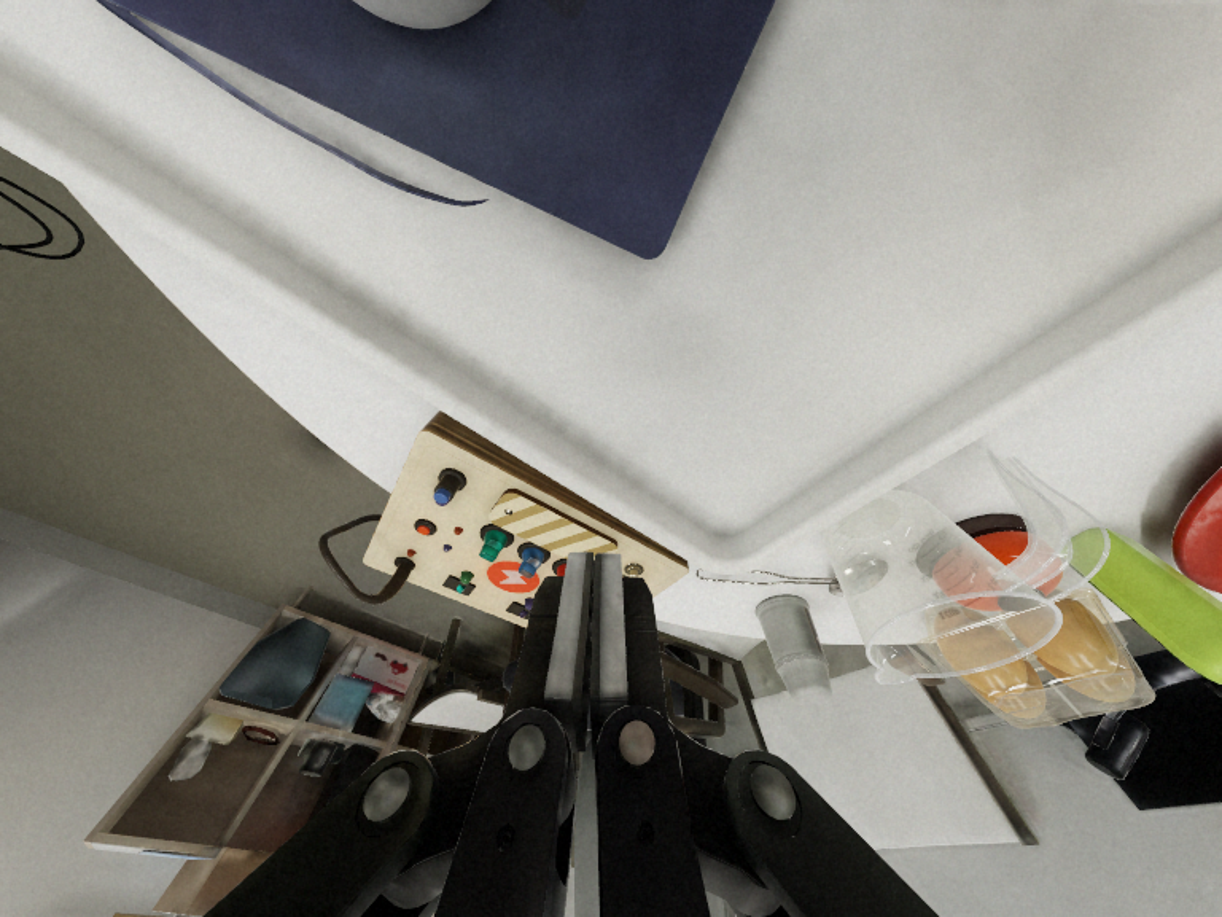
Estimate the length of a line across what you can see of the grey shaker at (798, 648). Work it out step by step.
Actual span ≈ 3.8 cm
Endpoints: (773, 658), (819, 641)
Span in the image = √((819 - 773)² + (658 - 641)²) = 49 px
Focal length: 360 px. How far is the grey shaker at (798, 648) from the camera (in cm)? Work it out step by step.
Depth = focal length × actual span / span in the image = 360 × 3.8 / 49 = 27.9 cm
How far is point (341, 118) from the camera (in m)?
0.137
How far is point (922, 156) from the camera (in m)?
0.135
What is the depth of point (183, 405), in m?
1.120
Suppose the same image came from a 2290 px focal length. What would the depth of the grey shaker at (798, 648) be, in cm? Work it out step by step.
Depth = focal length × actual span / span in the image = 2290 × 3.8 / 49 = 177.6 cm
